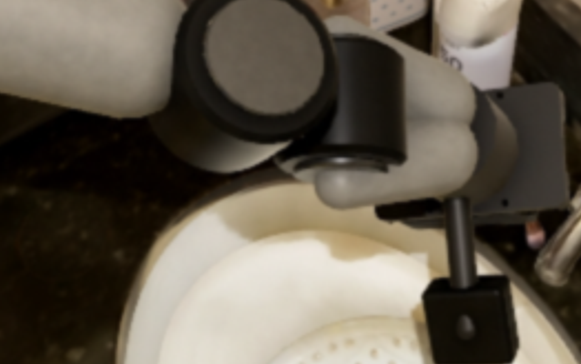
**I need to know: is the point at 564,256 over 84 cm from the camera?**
No

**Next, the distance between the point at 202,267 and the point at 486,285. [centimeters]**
27.3 cm

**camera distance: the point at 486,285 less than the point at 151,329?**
Yes

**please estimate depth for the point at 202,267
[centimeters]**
69.0 cm

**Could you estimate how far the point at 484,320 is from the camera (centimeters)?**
46.6 cm

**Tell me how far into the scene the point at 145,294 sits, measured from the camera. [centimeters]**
65.1 cm

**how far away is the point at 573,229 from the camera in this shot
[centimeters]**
42.4 cm

